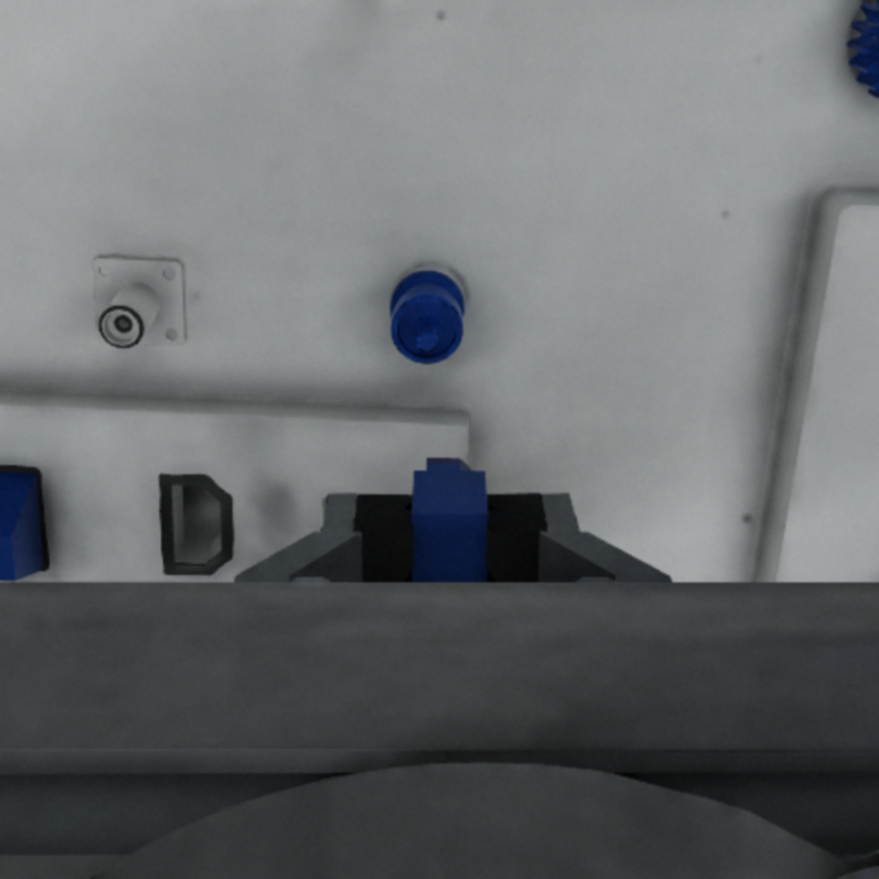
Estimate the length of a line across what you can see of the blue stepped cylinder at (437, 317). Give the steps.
True size ≈ 1.4 cm
Opposite edges: (390, 317), (463, 317)
Apparent size = 463 - 390 = 73 px
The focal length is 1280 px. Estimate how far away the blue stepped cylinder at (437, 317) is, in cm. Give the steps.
Distance = focal length × true size / apparent size = 1280 × 1.4 / 73 = 24.5 cm
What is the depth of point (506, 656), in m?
0.149
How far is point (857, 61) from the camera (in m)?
0.229
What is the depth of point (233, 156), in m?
0.241
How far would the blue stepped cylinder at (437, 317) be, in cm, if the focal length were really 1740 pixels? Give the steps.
Distance = focal length × true size / apparent size = 1740 × 1.4 / 73 = 33.4 cm
